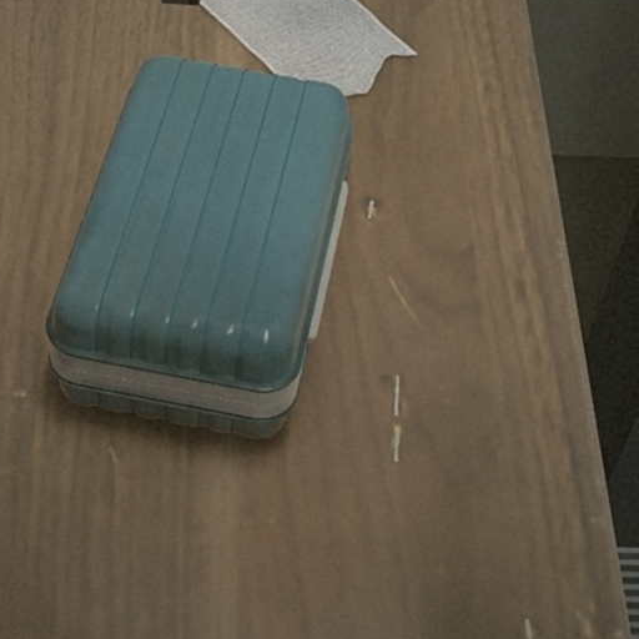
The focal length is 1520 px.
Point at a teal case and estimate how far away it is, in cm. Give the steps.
Location: (191, 281)
Edges: (84, 214), (329, 275)
Apparent span = √((329 − 84)² + (275 − 214)²) = 252 px
Real span ≈ 7.6 cm
Depth = focal length × real span / apparent span = 1520 × 7.6 / 252 = 45.8 cm
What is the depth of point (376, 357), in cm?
47.6
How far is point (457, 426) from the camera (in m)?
0.461
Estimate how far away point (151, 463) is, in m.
0.448
